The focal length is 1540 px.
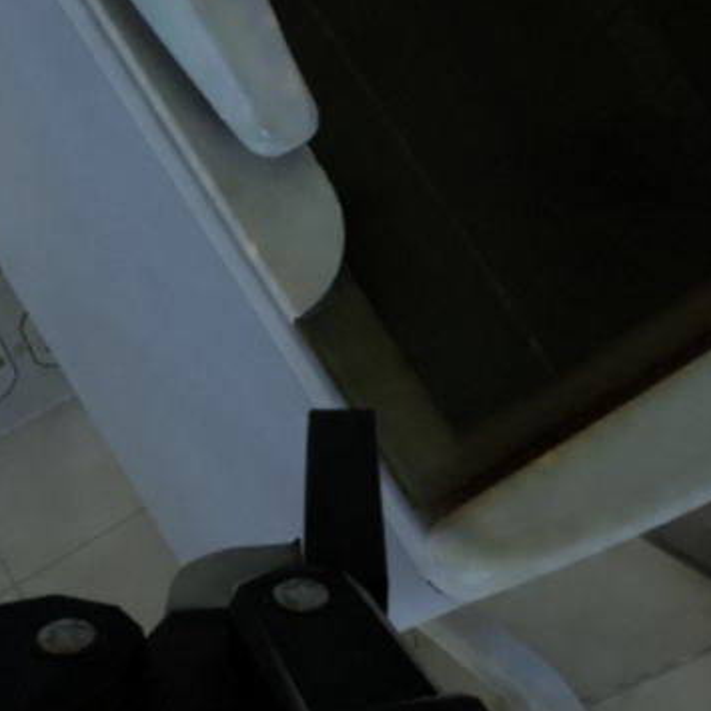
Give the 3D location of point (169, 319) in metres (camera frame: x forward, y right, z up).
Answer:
(0.327, -0.040, 0.008)

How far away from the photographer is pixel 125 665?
114 mm

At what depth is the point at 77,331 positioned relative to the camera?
1.368ft

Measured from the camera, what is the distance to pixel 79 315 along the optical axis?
1.326 feet

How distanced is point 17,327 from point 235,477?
0.392 meters

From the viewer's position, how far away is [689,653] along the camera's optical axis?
1.724 ft

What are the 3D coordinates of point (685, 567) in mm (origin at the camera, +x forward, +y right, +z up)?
(598, 127, -82)

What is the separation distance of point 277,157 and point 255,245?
0.65 inches

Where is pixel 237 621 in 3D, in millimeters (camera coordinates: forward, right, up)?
(121, -9, -21)

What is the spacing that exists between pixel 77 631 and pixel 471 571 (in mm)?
142

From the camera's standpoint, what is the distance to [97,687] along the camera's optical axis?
11.1 centimetres

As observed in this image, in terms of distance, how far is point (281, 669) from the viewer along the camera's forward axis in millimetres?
113

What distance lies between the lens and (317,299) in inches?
10.22

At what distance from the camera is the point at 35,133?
0.346 m

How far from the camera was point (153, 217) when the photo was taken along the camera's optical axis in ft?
0.981
